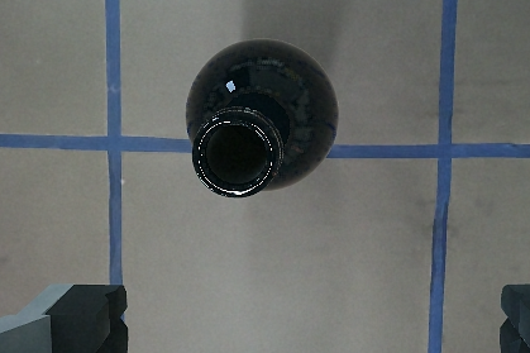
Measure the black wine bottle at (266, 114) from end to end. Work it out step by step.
True size ≈ 6.8 cm
Endpoints: (187, 129), (337, 102)
Size in pixels = √((337 − 187)² + (129 − 102)²) = 152 px
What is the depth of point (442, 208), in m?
0.437
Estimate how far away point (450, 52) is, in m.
0.424
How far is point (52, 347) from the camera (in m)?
0.107
